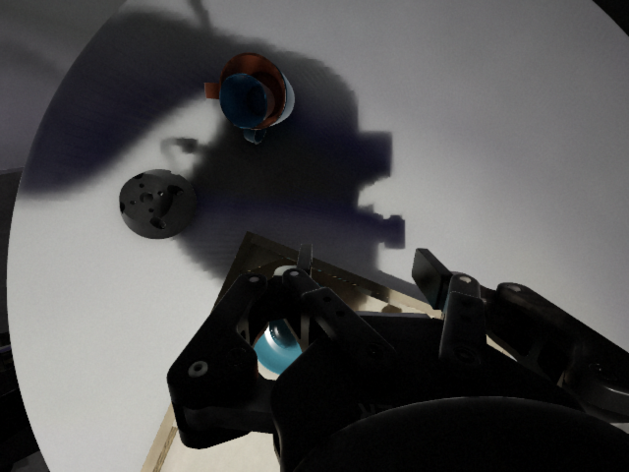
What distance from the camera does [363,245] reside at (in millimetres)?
287

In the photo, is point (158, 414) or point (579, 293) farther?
point (579, 293)

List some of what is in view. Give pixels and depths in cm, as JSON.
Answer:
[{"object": "blue cup", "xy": [251, 102], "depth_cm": 25.3}]

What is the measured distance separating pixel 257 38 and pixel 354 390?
364mm

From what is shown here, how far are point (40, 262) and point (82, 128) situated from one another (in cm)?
13.9

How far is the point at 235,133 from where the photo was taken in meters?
0.28

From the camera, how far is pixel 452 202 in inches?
12.19

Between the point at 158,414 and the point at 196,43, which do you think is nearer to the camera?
the point at 158,414

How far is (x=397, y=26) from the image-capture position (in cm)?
32.2

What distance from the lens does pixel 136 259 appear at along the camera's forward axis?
25.2 cm

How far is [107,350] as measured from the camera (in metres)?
0.24

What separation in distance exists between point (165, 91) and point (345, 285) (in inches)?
11.44

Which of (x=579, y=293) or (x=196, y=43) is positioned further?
(x=579, y=293)

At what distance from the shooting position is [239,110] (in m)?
0.24

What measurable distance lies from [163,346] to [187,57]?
12.28 inches

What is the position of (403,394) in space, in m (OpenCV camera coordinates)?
(0.023, 0.042, 0.065)

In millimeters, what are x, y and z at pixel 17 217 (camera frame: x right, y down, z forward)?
(-287, -18, 240)

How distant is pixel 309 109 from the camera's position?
0.29 m
